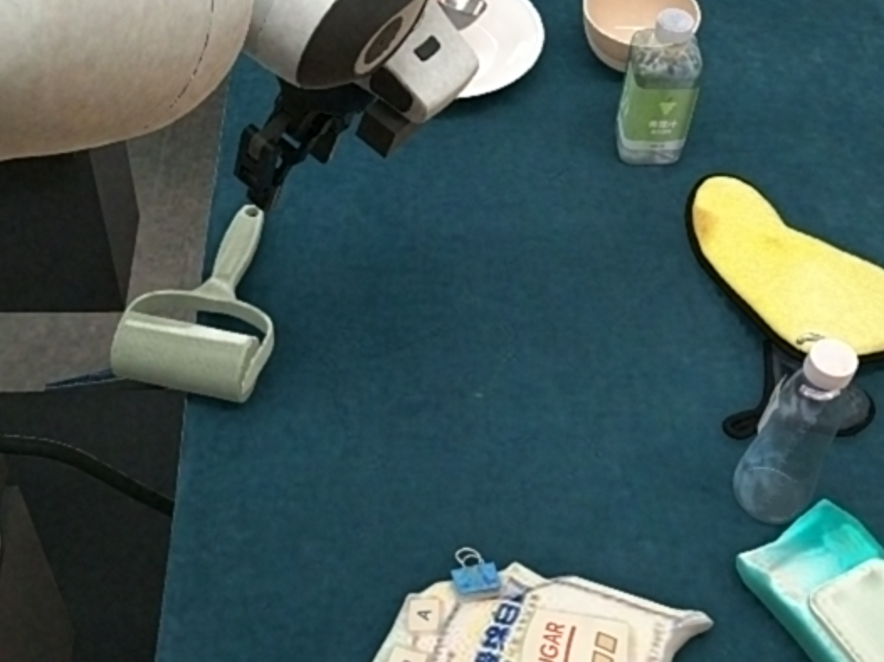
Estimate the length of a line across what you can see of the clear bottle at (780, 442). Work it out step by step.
Actual size ~ 5.3 cm
Edges: (757, 431), (821, 462)
Apparent size = sqrt((821 - 757)**2 + (462 - 431)**2) = 71 px
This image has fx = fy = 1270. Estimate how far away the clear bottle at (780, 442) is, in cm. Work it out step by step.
Depth = focal length * actual size / apparent size = 1270 * 5.3 / 71 = 94.8 cm
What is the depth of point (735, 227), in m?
1.134
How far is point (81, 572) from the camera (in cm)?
140.0
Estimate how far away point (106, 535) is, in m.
1.431
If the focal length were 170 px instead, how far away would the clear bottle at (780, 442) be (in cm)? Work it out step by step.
Depth = focal length * actual size / apparent size = 170 * 5.3 / 71 = 12.7 cm
